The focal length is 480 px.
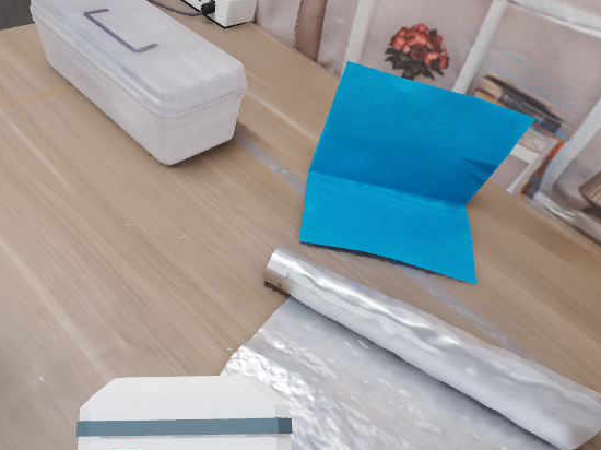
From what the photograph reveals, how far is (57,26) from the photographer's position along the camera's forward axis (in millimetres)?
623

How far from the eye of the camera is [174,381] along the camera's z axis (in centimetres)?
12.8

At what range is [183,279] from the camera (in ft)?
1.618

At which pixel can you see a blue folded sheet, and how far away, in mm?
[423,161], 670 mm

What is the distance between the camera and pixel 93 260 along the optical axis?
1.565 ft

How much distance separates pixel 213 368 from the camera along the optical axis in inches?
16.80

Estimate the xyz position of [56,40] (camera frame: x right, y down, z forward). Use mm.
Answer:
(-339, -244, 645)

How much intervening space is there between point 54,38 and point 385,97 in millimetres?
440

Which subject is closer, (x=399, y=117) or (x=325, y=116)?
(x=399, y=117)

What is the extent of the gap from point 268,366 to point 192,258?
0.164 metres

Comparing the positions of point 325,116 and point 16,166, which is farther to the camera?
point 325,116

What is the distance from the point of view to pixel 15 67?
0.688 m

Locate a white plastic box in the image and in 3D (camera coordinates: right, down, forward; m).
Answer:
[148,78], at (-0.181, -0.161, 0.551)

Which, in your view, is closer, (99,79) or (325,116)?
(99,79)

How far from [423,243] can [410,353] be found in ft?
0.607

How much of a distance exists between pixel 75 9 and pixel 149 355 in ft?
1.555

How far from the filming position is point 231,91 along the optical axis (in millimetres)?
615

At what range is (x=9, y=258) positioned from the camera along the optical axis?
1.471 ft

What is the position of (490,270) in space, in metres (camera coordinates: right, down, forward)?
(0.216, 0.064, 0.636)
